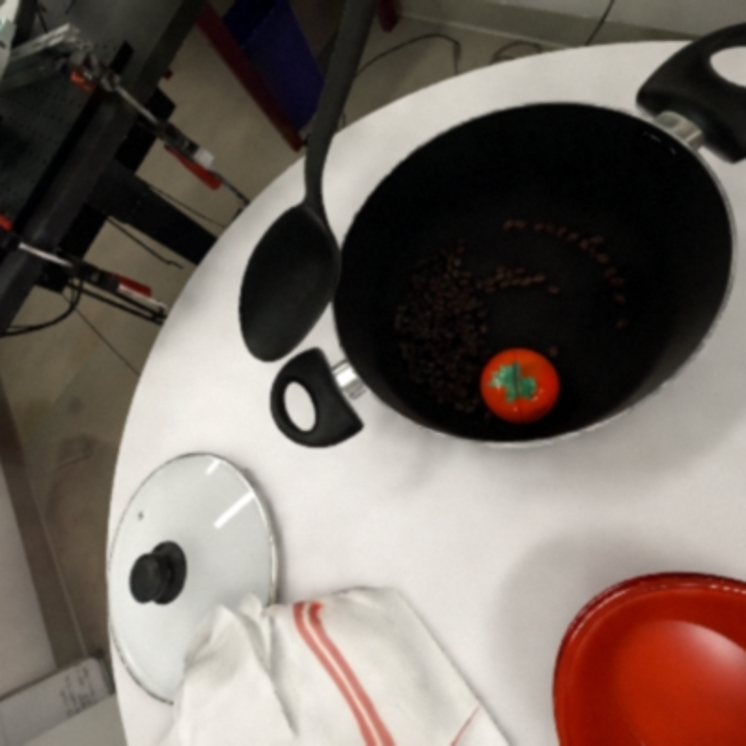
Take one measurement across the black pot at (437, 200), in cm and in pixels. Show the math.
True size ≈ 24.5 cm
Edges: (501, 108), (612, 421)
Size in the image = √((612 - 501)² + (421 - 108)²) = 332 px
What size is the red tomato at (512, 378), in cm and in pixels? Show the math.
True size ≈ 5.6 cm
Edges: (492, 358), (546, 412)
Size in the image = √((546 - 492)² + (412 - 358)²) = 76 px
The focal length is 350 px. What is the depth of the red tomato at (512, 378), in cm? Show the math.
Distance = focal length · true size / size in the image = 350 · 5.6 / 76 = 25.8 cm
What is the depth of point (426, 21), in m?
1.484
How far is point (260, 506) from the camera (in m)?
0.366
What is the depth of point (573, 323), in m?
0.301
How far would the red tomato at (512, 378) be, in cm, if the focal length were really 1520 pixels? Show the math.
Distance = focal length · true size / size in the image = 1520 · 5.6 / 76 = 112.0 cm
